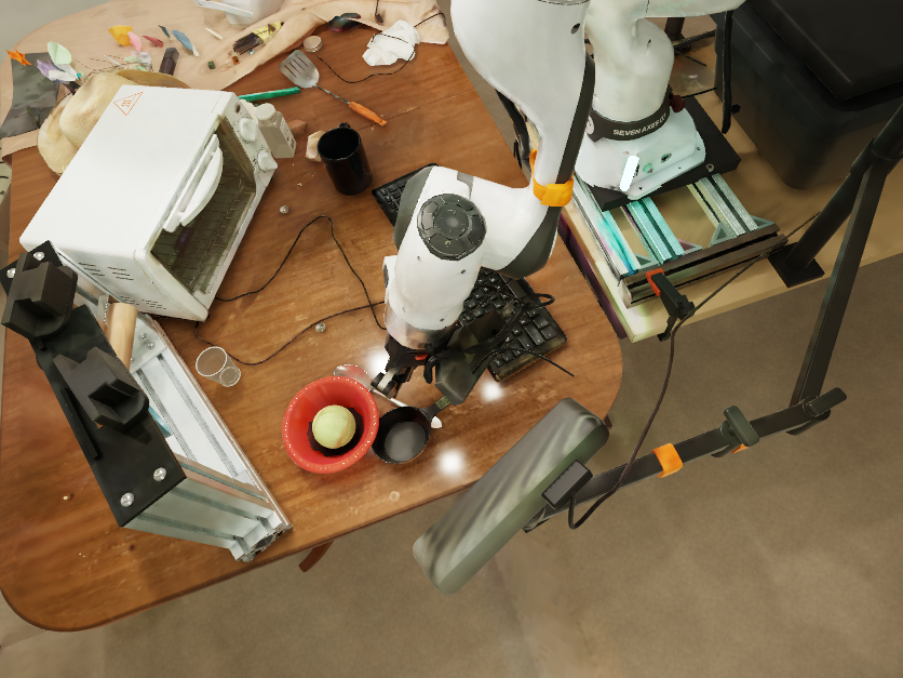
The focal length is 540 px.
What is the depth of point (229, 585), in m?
1.519
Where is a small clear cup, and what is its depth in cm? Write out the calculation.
Pixel: (214, 362)
Opposite edges: (202, 352), (234, 384)
Apparent size = √((234 - 202)² + (384 - 352)²) = 45 px
Real size ≈ 7.4 cm
Depth = focal length × real size / apparent size = 540 × 7.4 / 45 = 88.8 cm
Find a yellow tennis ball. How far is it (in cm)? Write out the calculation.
Pixel: (339, 421)
Opposite edges: (312, 427), (355, 427)
Apparent size = 355 - 312 = 43 px
Real size ≈ 6.3 cm
Depth = focal length × real size / apparent size = 540 × 6.3 / 43 = 79.1 cm
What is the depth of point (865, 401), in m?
1.523
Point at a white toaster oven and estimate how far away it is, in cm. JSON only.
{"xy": [164, 173], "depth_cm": 85.3}
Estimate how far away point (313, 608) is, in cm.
146.7
